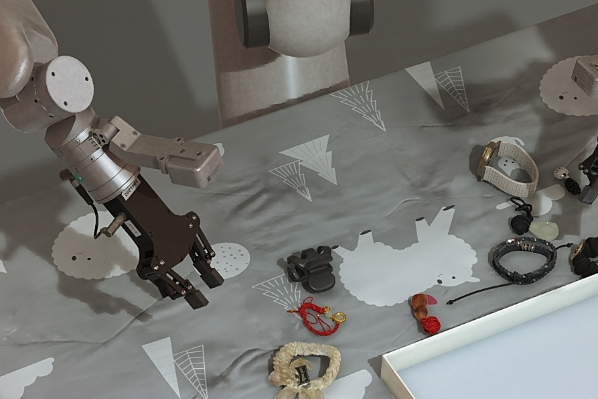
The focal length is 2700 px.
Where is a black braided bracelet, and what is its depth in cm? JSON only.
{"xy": [498, 253], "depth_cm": 296.7}
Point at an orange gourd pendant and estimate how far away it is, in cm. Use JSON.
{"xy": [418, 303], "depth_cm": 290.5}
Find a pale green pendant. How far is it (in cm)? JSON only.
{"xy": [536, 228], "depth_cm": 299.2}
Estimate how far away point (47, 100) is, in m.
2.643
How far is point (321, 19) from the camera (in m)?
3.076
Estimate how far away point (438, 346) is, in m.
2.854
